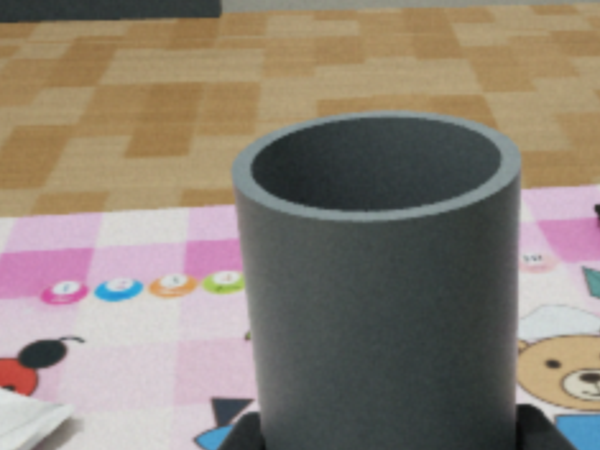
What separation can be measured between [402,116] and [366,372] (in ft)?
0.10

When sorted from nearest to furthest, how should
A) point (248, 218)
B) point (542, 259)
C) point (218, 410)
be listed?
point (248, 218) < point (218, 410) < point (542, 259)

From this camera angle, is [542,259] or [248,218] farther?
[542,259]

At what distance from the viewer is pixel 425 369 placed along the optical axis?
92 mm

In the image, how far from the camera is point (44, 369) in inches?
14.16

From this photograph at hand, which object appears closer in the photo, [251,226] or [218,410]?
[251,226]

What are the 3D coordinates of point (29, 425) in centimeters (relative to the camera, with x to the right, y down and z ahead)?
(-8.1, 6.0, 31.9)

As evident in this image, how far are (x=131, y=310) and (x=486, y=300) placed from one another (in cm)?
31.1

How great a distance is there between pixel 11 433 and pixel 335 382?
24.5 centimetres

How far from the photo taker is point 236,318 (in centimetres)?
38.4

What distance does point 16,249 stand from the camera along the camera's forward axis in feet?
1.45

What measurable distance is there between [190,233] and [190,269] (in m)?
0.03

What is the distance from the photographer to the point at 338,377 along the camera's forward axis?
0.304 ft

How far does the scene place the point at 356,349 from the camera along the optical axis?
9.1 cm

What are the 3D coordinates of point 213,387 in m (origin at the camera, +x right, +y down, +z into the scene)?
(-0.028, 0.053, 0.345)

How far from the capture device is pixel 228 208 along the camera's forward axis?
469mm

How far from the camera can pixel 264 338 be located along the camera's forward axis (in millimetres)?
98

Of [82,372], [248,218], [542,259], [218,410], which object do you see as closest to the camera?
[248,218]

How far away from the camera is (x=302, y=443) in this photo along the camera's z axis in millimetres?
99

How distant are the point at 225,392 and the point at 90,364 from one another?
0.168 ft

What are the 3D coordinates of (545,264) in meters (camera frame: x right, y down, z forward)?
(0.098, 0.016, 0.409)

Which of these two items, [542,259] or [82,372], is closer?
[82,372]
